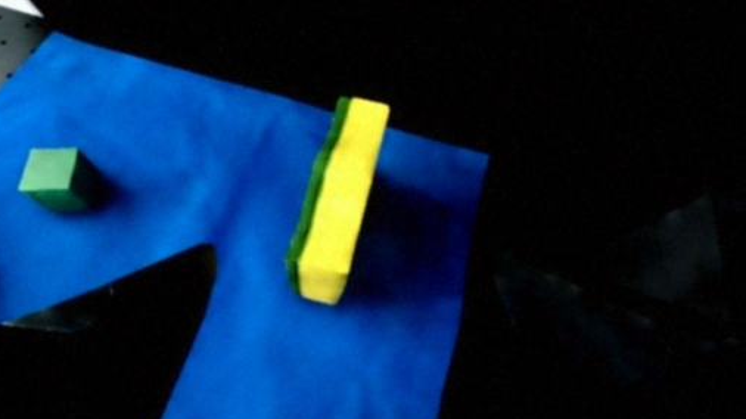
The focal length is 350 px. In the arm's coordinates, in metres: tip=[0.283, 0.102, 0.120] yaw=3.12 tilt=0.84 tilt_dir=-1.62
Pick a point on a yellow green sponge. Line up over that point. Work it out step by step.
Yellow green sponge: at (328, 273)
Going straight down, the gripper lands at: (331, 324)
Offset right in the image ≈ -0.006 m
Offset up in the image ≈ 0.011 m
Image right, in the arm's axes = (cos(yaw), sin(yaw)) = (cos(3.12), sin(3.12)) = (-1.000, 0.022)
Image up, in the arm's axes = (-sin(yaw), cos(yaw)) = (-0.022, -1.000)
Move = offset right · image right + offset up · image up = -0.006 · (-1.000, 0.022) + 0.011 · (-0.022, -1.000) = (0.006, -0.011) m
New position = tip + move = (0.283, 0.102) + (0.006, -0.011) = (0.289, 0.091) m
Length of the move = √(0.006² + (-0.011)²) = 0.013 m
Already lined up (within 0.02 m)? 0.013 < 0.02, so yes
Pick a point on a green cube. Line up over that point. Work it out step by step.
Green cube: at (56, 167)
Going straight down, the gripper lands at: (331, 324)
Offset right in the image ≈ -0.171 m
Offset up in the image ≈ 0.087 m
Image right, in the arm's axes = (cos(yaw), sin(yaw)) = (cos(3.12), sin(3.12)) = (-1.000, 0.022)
Image up, in the arm's axes = (-sin(yaw), cos(yaw)) = (-0.022, -1.000)
Move = offset right · image right + offset up · image up = -0.171 · (-1.000, 0.022) + 0.087 · (-0.022, -1.000) = (0.169, -0.091) m
New position = tip + move = (0.283, 0.102) + (0.169, -0.091) = (0.452, 0.011) m
Length of the move = √(0.169² + (-0.091)²) = 0.192 m
Already lined up (within 0.02 m)? 0.192 ≥ 0.02, so no
